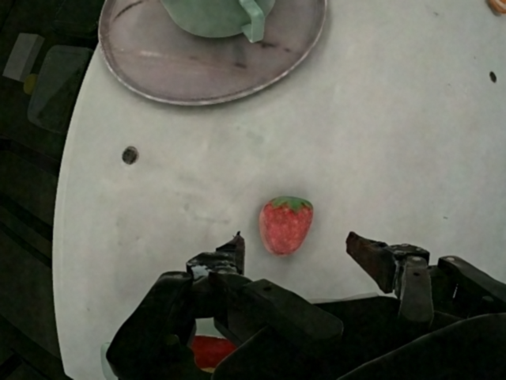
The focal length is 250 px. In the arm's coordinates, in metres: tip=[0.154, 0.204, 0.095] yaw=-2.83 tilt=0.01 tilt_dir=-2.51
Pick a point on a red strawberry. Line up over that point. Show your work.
Red strawberry: at (281, 221)
Spot straight below the gripper: (291, 231)
Offset right in the image ≈ -0.009 m
Offset up in the image ≈ 0.009 m
Image right, in the arm's axes = (cos(yaw), sin(yaw)) = (cos(-2.83), sin(-2.83)) = (-0.952, -0.307)
Image up, in the arm's axes = (-sin(yaw), cos(yaw)) = (0.307, -0.952)
Move = offset right · image right + offset up · image up = -0.009 · (-0.952, -0.307) + 0.009 · (0.307, -0.952) = (0.011, -0.006) m
New position = tip + move = (0.154, 0.204) + (0.011, -0.006) = (0.165, 0.198) m
Distance to move = √(0.011² + (-0.006)²) = 0.013 m
Already lined up (within 0.02 m)? 0.013 < 0.02, so yes
